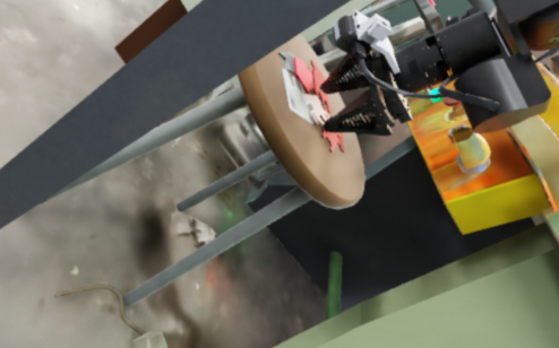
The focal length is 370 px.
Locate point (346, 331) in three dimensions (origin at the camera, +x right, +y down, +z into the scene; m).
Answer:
(0.107, 0.253, 0.618)

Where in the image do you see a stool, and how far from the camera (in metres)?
(345, 179), 0.519 metres

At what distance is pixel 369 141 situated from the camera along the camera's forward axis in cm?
187.3

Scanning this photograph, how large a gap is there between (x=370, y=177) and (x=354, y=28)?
1.720 feet

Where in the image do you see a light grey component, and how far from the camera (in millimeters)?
[297, 104], 463 millimeters

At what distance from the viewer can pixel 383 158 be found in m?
0.884

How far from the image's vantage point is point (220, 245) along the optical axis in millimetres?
594

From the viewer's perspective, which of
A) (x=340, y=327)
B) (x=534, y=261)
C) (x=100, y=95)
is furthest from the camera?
(x=340, y=327)

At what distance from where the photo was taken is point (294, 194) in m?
0.530

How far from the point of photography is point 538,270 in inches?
18.77

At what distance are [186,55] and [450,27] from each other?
33.4 cm

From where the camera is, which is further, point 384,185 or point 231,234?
point 384,185

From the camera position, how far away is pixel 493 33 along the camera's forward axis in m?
0.390

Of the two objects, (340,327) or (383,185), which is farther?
(383,185)

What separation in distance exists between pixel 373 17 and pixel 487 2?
3.795ft

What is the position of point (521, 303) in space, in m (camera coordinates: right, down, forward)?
(0.319, 0.169, 0.517)

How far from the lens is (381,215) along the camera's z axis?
3.166 ft

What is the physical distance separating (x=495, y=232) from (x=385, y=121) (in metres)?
0.654

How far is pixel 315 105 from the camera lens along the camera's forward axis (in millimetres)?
499
